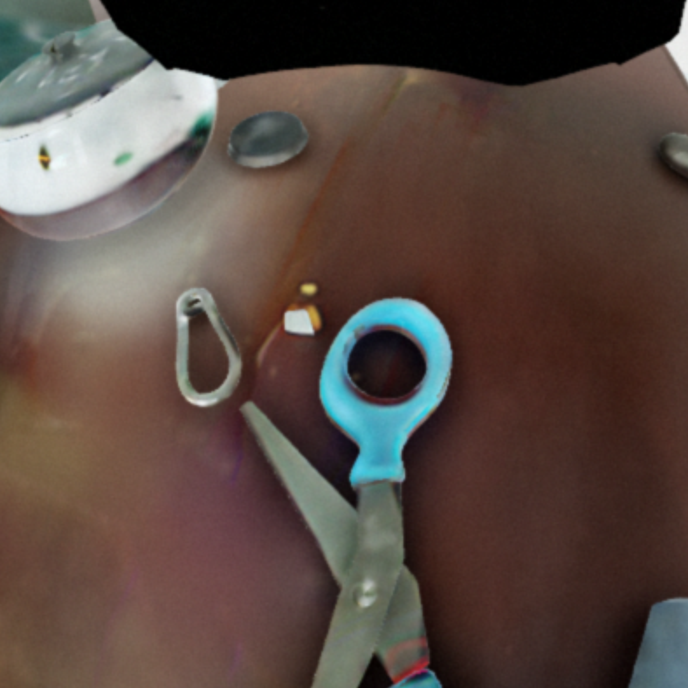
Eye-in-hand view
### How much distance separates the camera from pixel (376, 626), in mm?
101 millimetres

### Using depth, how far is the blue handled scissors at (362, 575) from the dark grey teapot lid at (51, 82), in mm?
167 millimetres

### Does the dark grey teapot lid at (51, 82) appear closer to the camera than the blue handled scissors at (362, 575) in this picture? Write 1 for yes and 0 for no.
0

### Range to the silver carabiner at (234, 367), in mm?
141 millimetres

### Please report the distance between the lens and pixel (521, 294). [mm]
151 millimetres

